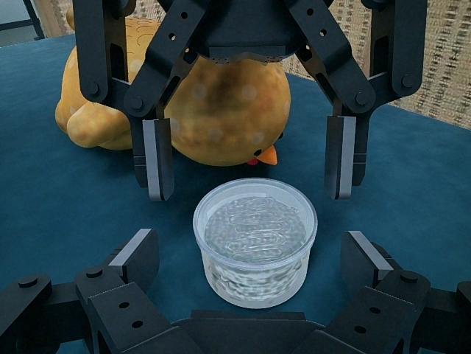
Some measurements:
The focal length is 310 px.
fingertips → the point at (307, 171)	106 millimeters
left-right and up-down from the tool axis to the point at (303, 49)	25 millimeters to the right; 91 millimeters up
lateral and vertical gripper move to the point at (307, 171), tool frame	44 millimeters to the right; 16 millimeters up
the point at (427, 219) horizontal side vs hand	right
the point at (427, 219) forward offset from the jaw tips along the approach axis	47 millimeters
